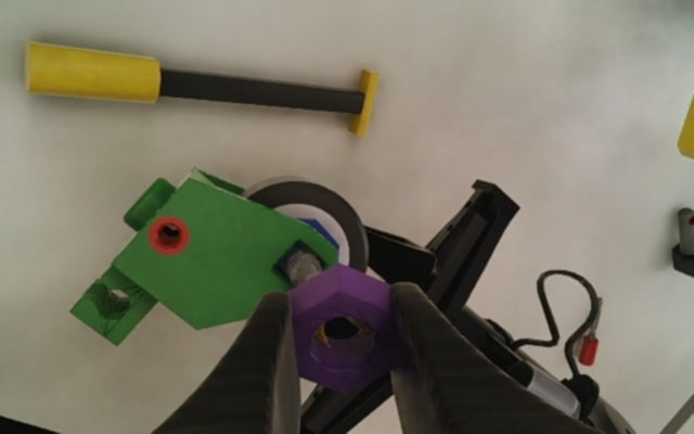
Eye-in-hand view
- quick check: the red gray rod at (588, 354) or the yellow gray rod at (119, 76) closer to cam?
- the yellow gray rod
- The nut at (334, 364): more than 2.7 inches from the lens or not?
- yep
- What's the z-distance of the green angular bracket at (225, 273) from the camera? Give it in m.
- around 0.197 metres
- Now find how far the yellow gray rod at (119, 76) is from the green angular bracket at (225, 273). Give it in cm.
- around 8.7 centimetres
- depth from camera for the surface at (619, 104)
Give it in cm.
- around 41.3 centimetres
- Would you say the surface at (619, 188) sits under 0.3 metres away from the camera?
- nope
